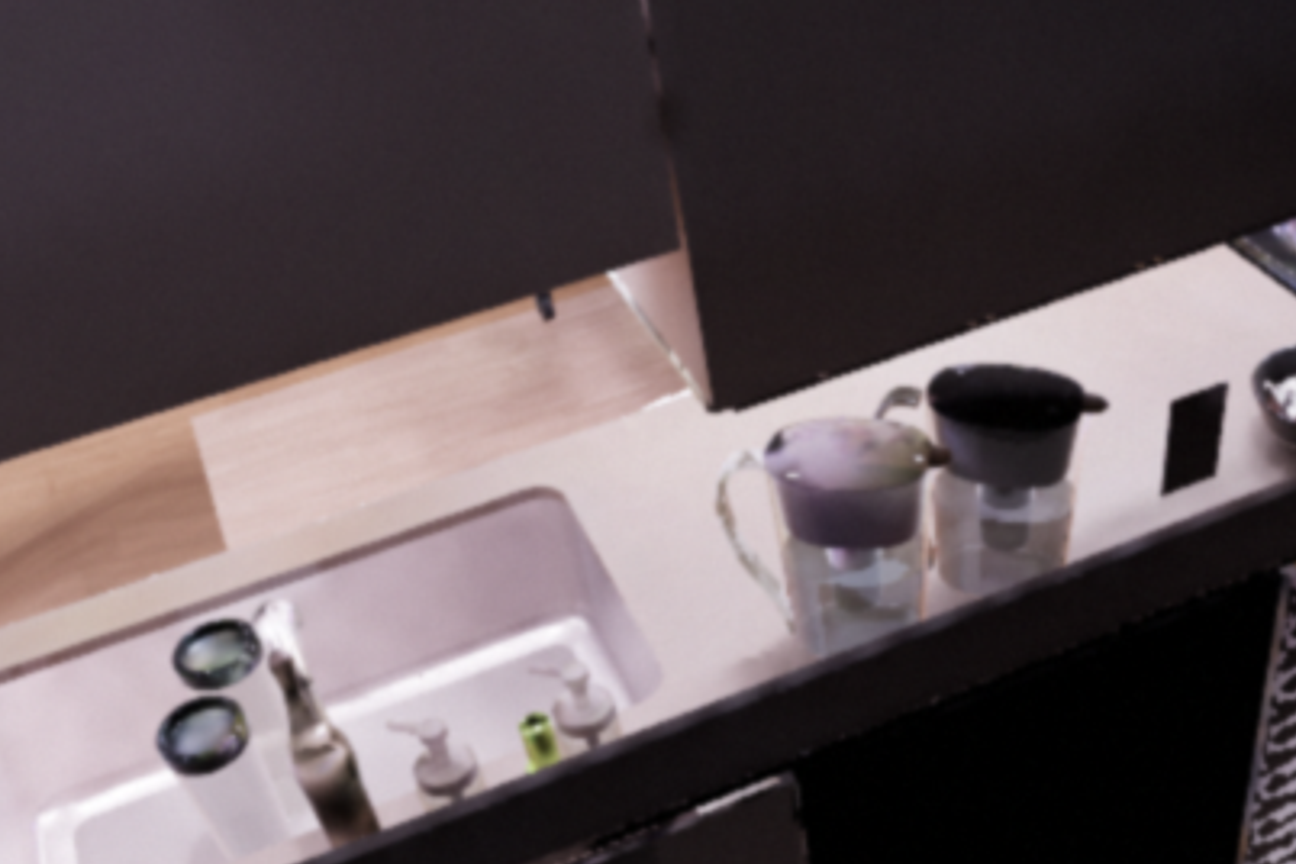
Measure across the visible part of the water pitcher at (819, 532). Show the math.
Physical size ≈ 21.8 cm
Edge pixels: (715, 515), (928, 550)
Size in the image = √((928 − 715)² + (550 − 515)²) = 216 px
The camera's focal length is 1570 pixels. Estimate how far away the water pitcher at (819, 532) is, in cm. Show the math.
Distance = focal length × physical size / size in the image = 1570 × 21.8 / 216 = 158.5 cm
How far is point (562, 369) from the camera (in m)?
3.75
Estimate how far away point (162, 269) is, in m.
1.01
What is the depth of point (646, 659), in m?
1.80
